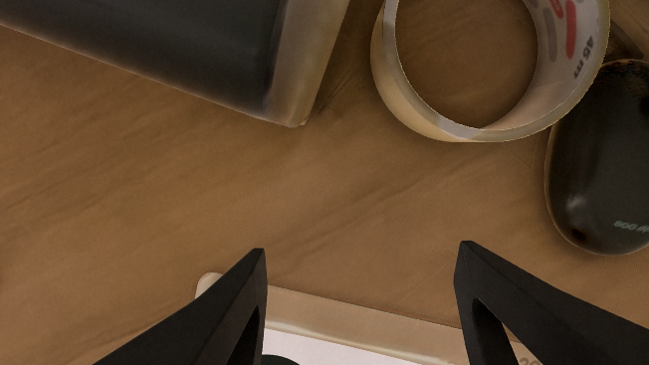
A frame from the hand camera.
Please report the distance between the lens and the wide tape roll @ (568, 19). Approx. 0.194 m.
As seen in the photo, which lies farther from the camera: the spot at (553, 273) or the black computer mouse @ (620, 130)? The spot at (553, 273).
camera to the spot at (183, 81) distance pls Approx. 0.082 m.
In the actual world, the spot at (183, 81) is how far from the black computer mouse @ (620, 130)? Approx. 0.197 m.
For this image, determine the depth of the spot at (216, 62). Approx. 0.073 m.
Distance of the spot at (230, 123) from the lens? Approx. 0.228 m.
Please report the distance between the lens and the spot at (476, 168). Approx. 0.230 m.
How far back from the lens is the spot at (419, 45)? Approx. 0.224 m.
